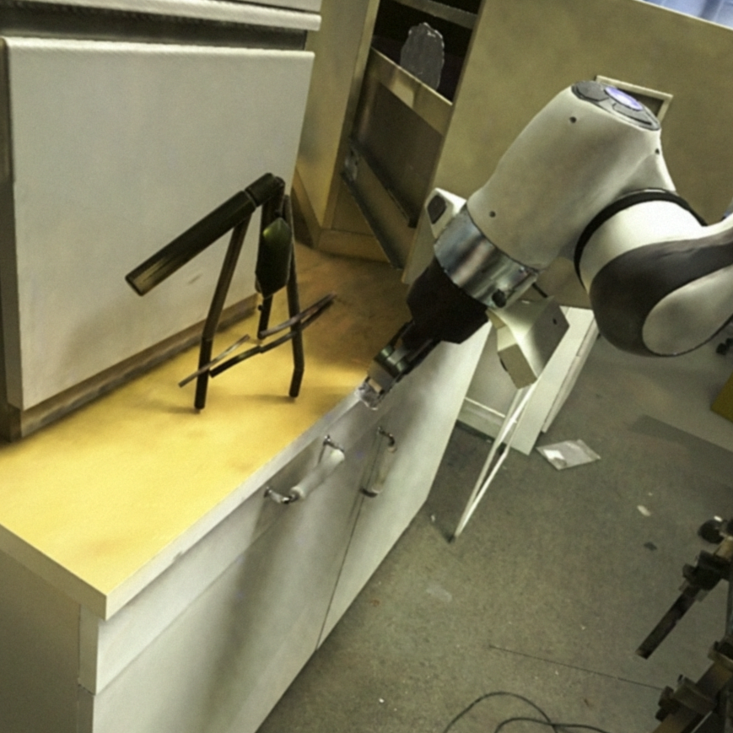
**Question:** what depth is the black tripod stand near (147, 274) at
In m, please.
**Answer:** 0.50 meters.

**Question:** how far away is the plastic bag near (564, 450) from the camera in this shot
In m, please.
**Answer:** 2.44 meters.

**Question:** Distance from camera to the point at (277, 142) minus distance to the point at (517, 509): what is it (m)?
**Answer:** -1.37 meters.

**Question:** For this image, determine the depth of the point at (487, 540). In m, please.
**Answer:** 1.92 meters.

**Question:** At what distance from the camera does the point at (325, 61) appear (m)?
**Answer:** 1.16 meters.

